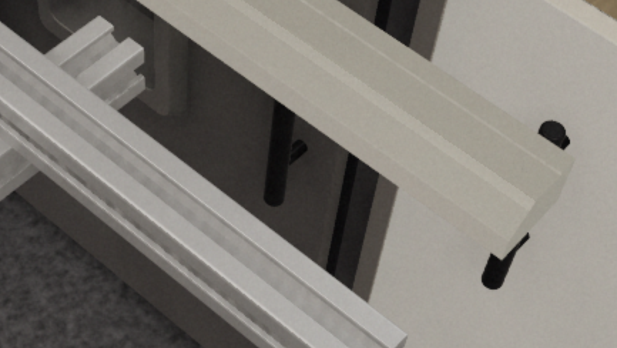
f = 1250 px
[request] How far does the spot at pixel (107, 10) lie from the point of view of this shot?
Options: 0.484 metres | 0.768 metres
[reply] 0.768 metres
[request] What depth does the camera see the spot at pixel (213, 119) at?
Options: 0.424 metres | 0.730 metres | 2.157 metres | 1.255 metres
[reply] 0.730 metres
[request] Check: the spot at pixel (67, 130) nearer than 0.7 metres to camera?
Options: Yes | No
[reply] Yes
